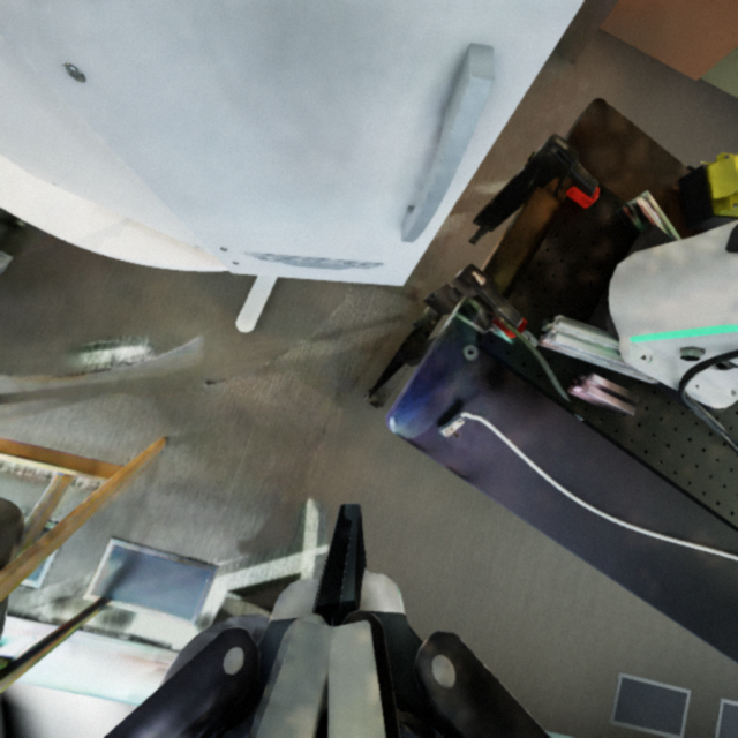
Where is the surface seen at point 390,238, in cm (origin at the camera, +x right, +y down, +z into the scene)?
(2.3, -13.8, 25.3)

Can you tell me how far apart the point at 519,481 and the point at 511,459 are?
0.095ft

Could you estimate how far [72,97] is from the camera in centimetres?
13.3

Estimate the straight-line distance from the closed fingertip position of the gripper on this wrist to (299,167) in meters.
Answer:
0.227

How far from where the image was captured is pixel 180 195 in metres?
0.201

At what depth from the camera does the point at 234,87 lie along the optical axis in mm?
127

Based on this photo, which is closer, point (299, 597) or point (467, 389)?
point (299, 597)

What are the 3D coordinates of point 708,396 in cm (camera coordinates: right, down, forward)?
(41.6, 3.3, 29.4)

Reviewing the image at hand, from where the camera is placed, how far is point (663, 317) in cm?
25.5

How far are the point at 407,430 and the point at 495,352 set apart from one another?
147 millimetres

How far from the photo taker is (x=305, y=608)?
67 mm

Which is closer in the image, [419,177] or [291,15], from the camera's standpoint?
[291,15]

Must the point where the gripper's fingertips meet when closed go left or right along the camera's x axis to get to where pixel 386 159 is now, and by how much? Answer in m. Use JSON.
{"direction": "right", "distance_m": 0.020}

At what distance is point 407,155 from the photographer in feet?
0.531

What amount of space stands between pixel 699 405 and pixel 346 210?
18.86 inches

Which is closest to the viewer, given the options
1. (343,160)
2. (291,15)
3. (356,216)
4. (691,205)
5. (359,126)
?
(291,15)

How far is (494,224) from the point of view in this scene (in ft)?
1.407

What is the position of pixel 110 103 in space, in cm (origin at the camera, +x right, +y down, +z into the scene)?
(-14.6, -15.0, 13.5)

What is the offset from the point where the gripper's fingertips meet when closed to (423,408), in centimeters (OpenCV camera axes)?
(7.6, -1.7, 19.3)

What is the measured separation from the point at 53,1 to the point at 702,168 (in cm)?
67.8

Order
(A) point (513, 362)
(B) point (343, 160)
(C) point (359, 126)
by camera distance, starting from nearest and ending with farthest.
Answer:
(C) point (359, 126) → (B) point (343, 160) → (A) point (513, 362)

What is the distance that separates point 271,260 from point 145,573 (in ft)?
4.737

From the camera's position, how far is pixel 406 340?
1095 mm

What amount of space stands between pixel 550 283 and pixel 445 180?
257mm

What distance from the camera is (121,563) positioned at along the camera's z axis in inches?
38.71

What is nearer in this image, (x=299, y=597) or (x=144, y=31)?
(x=299, y=597)

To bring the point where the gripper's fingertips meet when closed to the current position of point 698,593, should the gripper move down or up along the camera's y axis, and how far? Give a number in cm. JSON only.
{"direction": "down", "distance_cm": 23.4}
